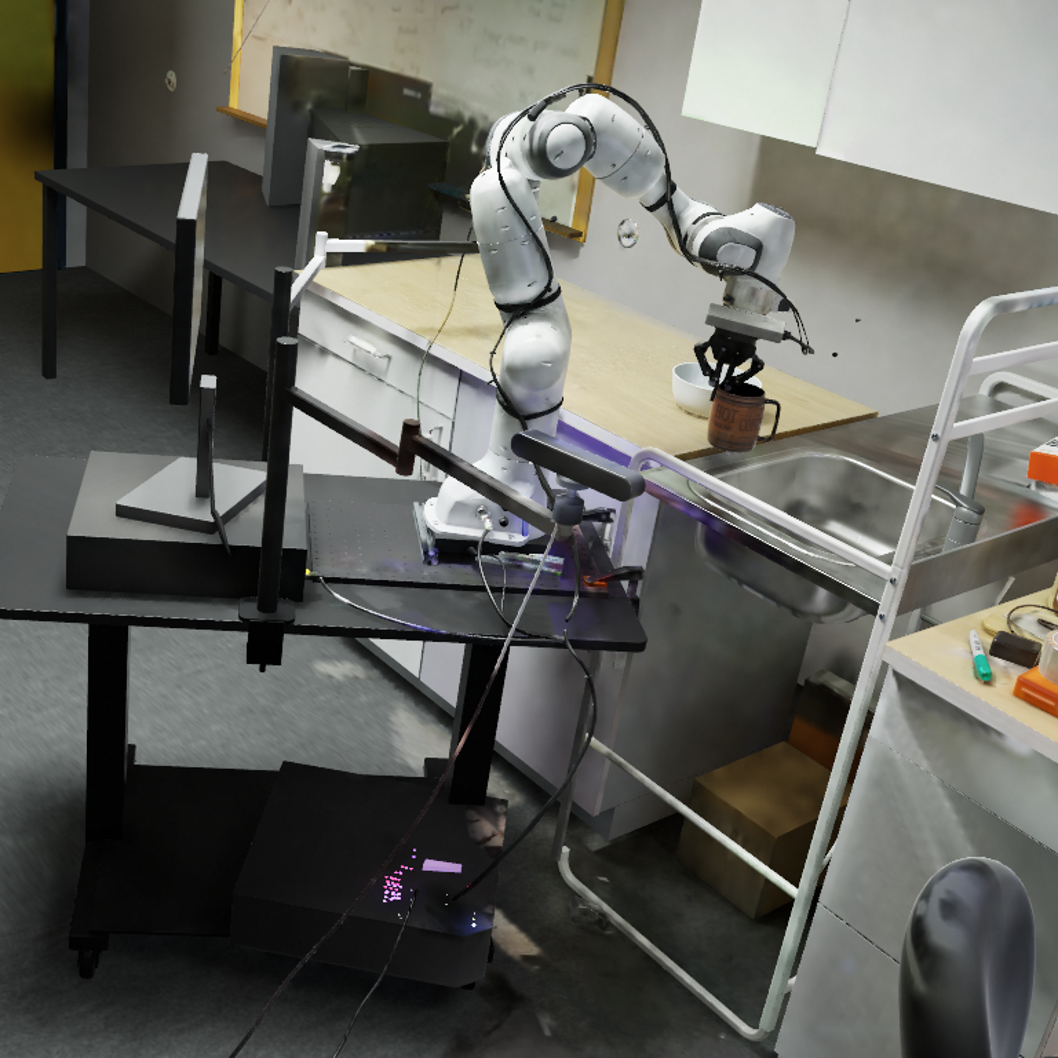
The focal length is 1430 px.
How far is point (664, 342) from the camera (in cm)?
326.8
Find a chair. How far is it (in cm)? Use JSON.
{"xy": [956, 970], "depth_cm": 133.9}
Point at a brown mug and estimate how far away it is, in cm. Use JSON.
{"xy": [745, 408], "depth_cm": 256.7}
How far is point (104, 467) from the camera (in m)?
2.492
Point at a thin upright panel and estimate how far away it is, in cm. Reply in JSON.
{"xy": [189, 233], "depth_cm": 214.4}
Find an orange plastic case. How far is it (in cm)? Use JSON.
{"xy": [1044, 690], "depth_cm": 191.5}
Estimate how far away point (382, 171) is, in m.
4.304
